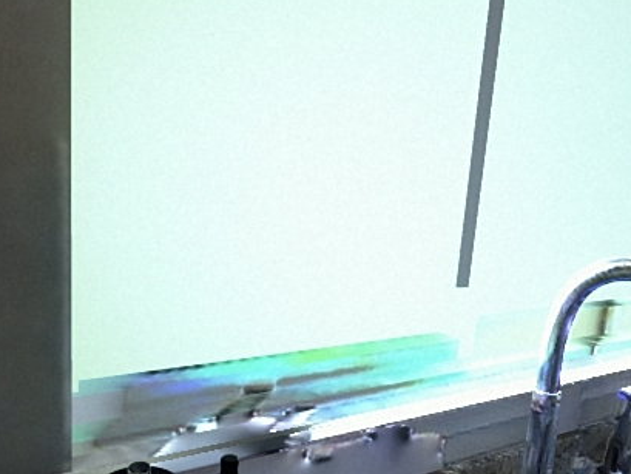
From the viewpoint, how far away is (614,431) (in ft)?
2.97

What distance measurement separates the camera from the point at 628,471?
2.885 feet

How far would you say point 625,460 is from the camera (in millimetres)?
881

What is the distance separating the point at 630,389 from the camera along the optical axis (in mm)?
873

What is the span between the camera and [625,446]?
881mm

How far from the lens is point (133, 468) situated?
1.475ft
